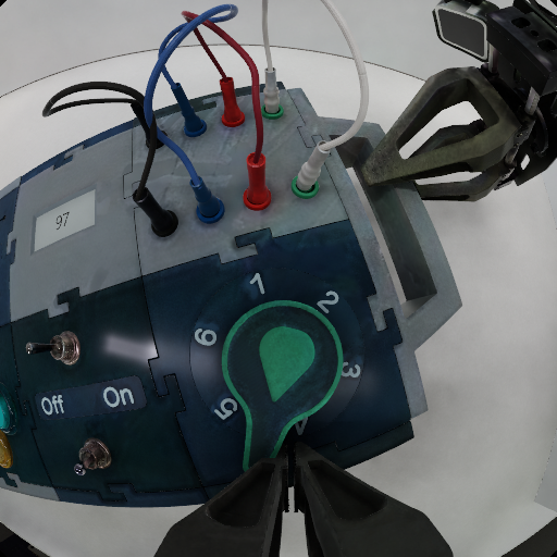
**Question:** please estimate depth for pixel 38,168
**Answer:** 0.125m

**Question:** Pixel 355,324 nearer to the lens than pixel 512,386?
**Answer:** yes

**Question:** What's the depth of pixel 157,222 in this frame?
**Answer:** 0.107m

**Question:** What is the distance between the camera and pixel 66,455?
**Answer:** 0.087m

